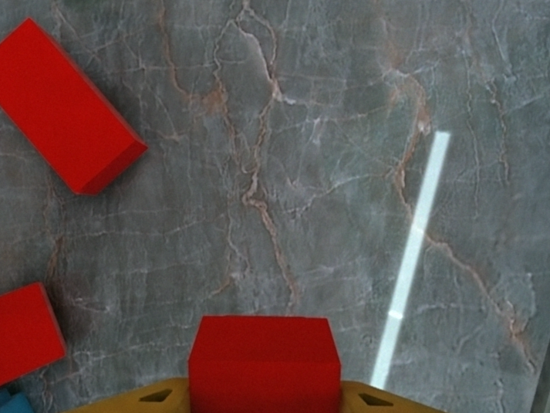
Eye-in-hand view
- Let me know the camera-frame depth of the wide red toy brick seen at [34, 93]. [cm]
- roughly 14.7 centimeters
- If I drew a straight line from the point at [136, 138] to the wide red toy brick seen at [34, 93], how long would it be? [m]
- roughly 0.042 meters
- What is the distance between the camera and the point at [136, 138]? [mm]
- roughly 153 millimeters
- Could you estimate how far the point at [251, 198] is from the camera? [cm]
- roughly 17.4 centimeters
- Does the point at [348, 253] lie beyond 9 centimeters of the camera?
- yes
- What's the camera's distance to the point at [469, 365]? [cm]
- roughly 17.7 centimeters
